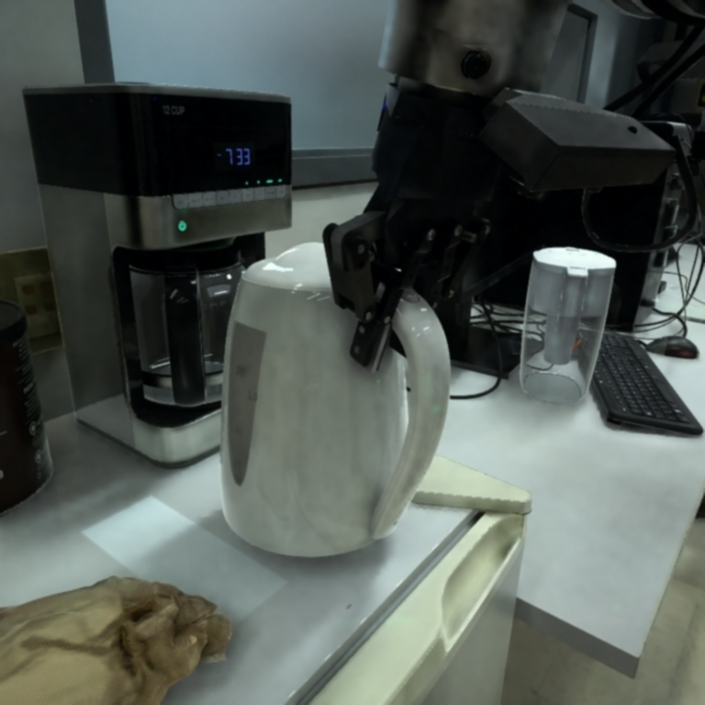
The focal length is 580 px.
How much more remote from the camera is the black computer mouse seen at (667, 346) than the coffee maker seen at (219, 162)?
761 mm

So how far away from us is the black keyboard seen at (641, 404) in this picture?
1015 mm

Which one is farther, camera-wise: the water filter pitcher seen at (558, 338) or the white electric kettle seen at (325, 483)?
the water filter pitcher

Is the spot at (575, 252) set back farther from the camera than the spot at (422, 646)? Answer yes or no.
yes

